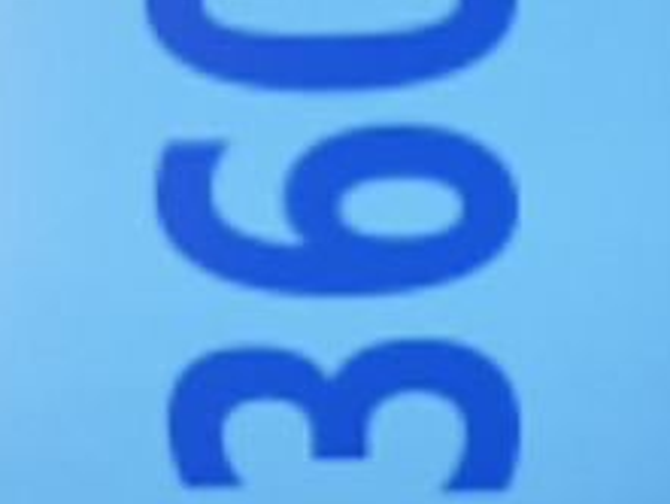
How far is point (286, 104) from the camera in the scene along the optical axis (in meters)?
0.061

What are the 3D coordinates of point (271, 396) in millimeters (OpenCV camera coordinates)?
(-2, 5, 62)

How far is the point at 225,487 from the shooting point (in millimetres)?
63

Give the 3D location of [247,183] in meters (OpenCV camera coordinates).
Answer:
(-0.003, -0.002, 0.061)

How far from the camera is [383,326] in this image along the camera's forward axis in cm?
6.2

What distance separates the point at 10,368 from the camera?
0.204ft

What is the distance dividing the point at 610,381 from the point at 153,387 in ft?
0.053

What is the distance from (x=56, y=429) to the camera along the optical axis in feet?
0.205

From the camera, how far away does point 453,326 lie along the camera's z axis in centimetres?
6.2

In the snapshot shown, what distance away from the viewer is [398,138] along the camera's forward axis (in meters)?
0.061

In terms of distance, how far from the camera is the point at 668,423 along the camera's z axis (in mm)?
63

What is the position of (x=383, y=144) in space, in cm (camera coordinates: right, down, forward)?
(0.2, -0.4, 6.1)

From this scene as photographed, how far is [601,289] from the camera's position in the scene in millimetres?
62
